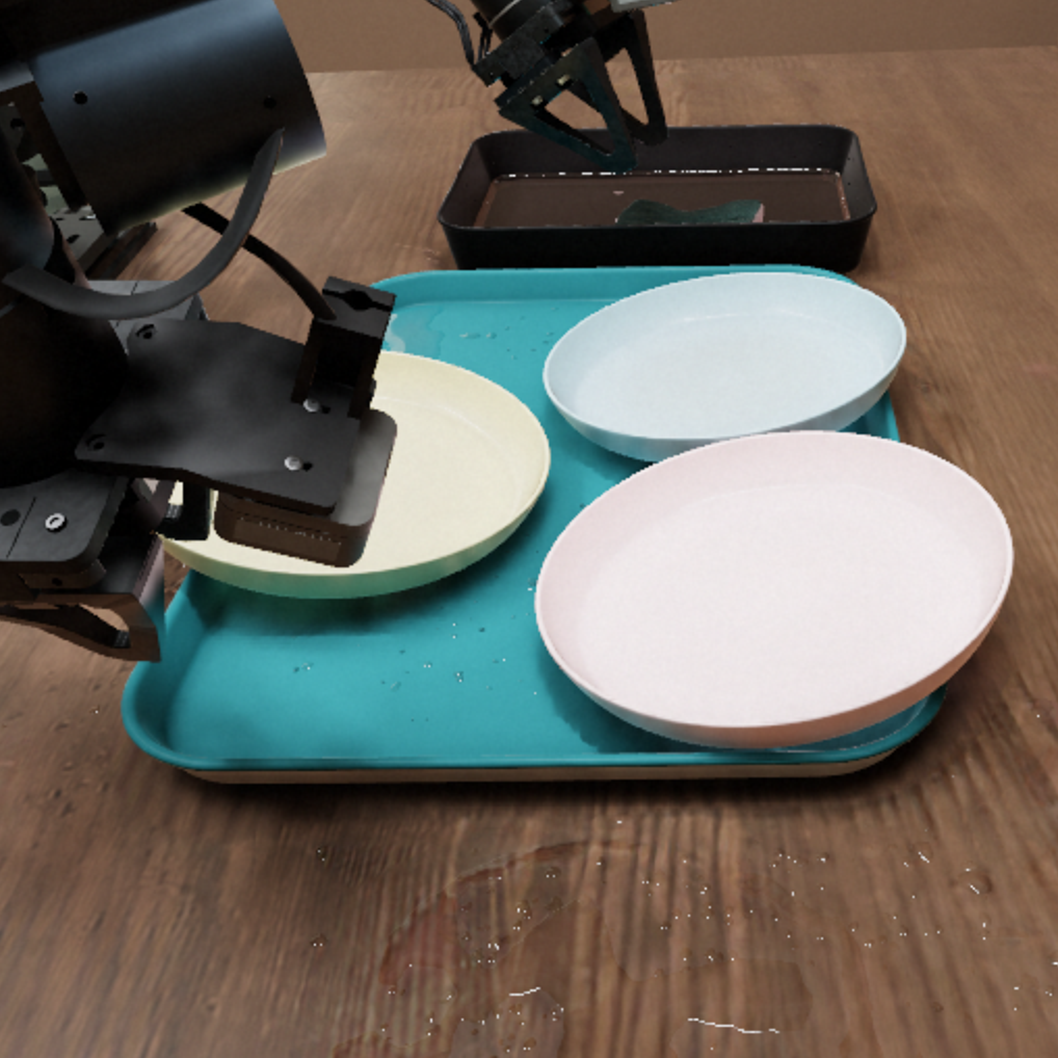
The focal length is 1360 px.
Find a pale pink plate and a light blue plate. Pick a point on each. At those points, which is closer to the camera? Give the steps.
Pale pink plate: at (705, 564), depth ≈ 55.6 cm
Light blue plate: at (755, 341), depth ≈ 72.8 cm
Depths: 55.6 < 72.8
Closer to the camera: pale pink plate
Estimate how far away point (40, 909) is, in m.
0.43
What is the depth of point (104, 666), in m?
0.53
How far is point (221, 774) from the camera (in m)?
0.46
